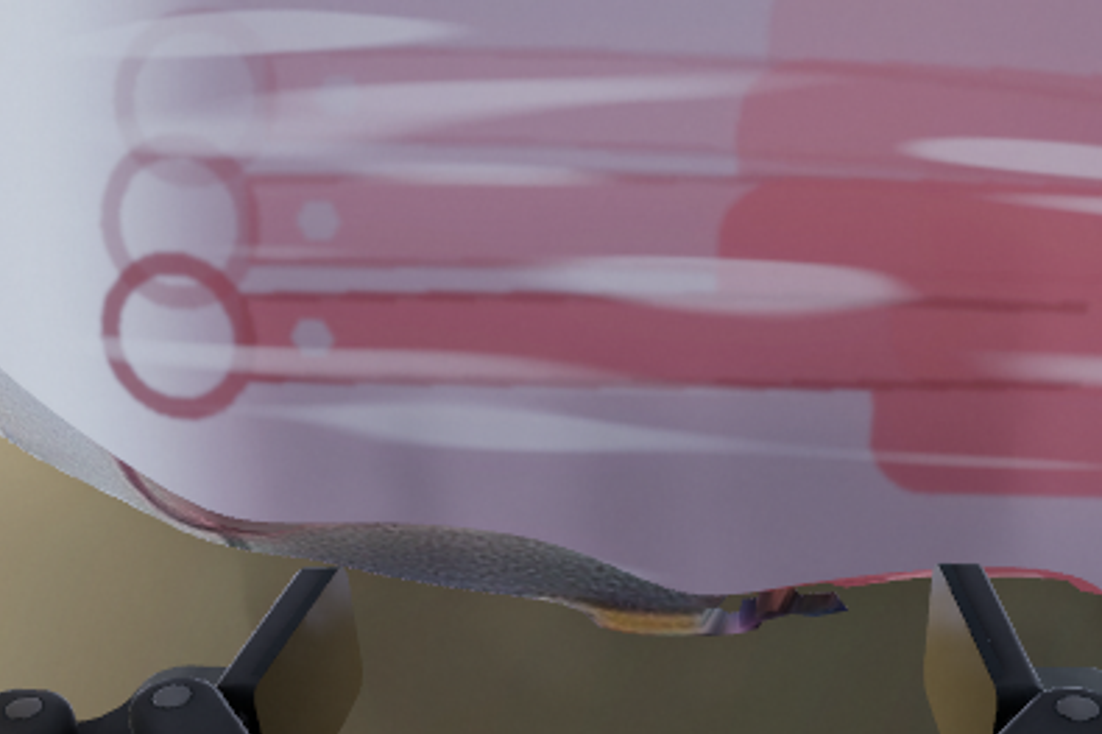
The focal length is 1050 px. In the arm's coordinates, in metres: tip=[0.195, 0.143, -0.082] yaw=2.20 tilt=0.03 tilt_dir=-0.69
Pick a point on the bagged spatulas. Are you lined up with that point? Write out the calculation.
Bagged spatulas: pixel (456, 230)
Spot straight below the gripper: (649, 545)
Error right in the image ≈ -0.030 m
Error up in the image ≈ 0.055 m
Image right, in the arm's axes = (cos(yaw), sin(yaw)) = (cos(2.20), sin(2.20)) = (-0.589, 0.808)
Image up, in the arm's axes = (-sin(yaw), cos(yaw)) = (-0.808, -0.589)
Move = error right · image right + error up · image up = -0.030 · (-0.589, 0.808) + 0.055 · (-0.808, -0.589) = (-0.027, -0.057) m
Target = tip + move = (0.195, 0.143) + (-0.027, -0.057) = (0.168, 0.086) m
Distance to move = √((-0.027)² + (-0.057)²) = 0.063 m
Lined up (within 0.02 m)? 0.063 ≥ 0.02, so no
